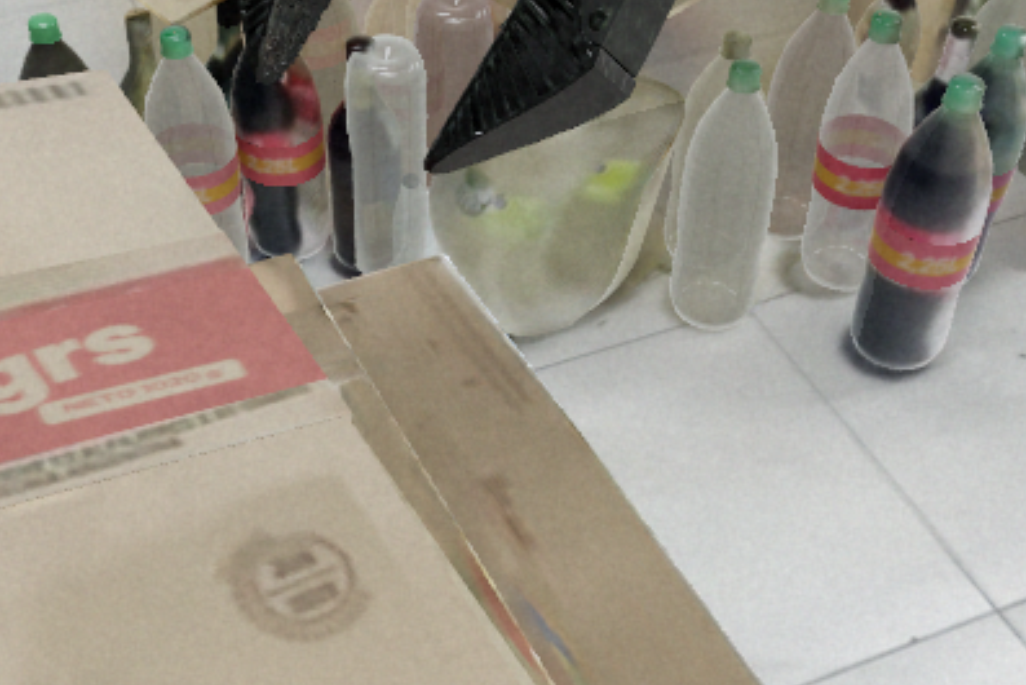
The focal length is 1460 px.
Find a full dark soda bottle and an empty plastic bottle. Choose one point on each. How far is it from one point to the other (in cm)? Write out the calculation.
Full dark soda bottle: at (936, 171), depth ≈ 154.2 cm
Empty plastic bottle: at (732, 158), depth ≈ 162.0 cm
Offset in the image plane ≈ 20.2 cm
Depth offset = 162.0 − 154.2 = 7.8 cm
Total distance = √(offset in the image plane² + depth offset²) = √(20.2² + 7.8²) = 21.7 cm
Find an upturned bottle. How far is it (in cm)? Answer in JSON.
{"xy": [401, 112], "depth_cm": 166.9}
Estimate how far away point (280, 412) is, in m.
0.381
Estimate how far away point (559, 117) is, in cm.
35.8
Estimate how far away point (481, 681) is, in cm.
33.5
